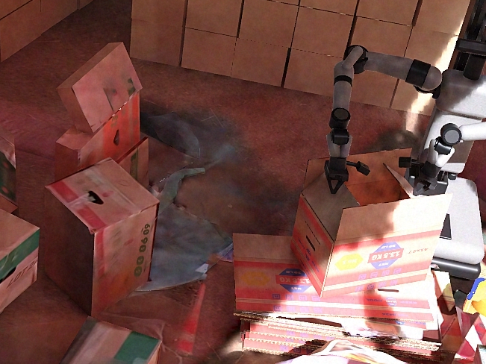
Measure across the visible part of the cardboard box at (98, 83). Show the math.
Actual size ≈ 22.0 cm
Opposite edges: (82, 65), (119, 108)
Size in the image = √((119 − 82)² + (108 − 65)²) = 57 px
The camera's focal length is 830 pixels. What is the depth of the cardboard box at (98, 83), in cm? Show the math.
Distance = focal length × actual size / size in the image = 830 × 22.0 / 57 = 320.4 cm
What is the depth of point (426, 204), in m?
2.774
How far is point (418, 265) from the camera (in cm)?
294.7
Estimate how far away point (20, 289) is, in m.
2.713
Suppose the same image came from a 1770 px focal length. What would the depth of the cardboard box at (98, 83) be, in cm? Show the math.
Distance = focal length × actual size / size in the image = 1770 × 22.0 / 57 = 683.2 cm
